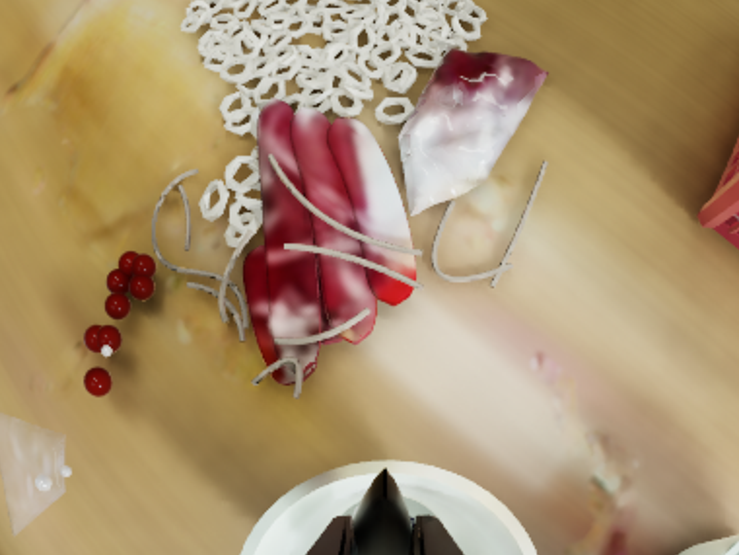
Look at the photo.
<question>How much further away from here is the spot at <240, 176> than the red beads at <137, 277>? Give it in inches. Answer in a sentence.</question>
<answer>Subtracting the depth of the red beads at <137, 277> from that of the spot at <240, 176> gives 1.5 inches.</answer>
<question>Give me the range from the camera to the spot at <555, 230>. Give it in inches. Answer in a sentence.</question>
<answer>Measured from the camera, the spot at <555, 230> is 8.3 inches away.</answer>
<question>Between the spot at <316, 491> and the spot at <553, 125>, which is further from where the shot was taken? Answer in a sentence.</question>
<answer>Between the spot at <553, 125> and the spot at <316, 491>, the more distant from the lens is the spot at <553, 125>.</answer>
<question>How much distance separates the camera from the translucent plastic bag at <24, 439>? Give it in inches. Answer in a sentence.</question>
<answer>The translucent plastic bag at <24, 439> appears at a camera distance of 7.1 inches.</answer>
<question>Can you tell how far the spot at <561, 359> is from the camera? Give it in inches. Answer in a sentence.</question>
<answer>Along the camera's viewing axis, the spot at <561, 359> is 7.7 inches out.</answer>
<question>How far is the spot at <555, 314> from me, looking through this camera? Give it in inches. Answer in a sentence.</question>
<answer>The spot at <555, 314> is at a depth of 7.9 inches.</answer>
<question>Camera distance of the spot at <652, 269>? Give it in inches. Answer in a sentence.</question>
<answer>The z-distance from the camera to the spot at <652, 269> is 8.0 inches.</answer>
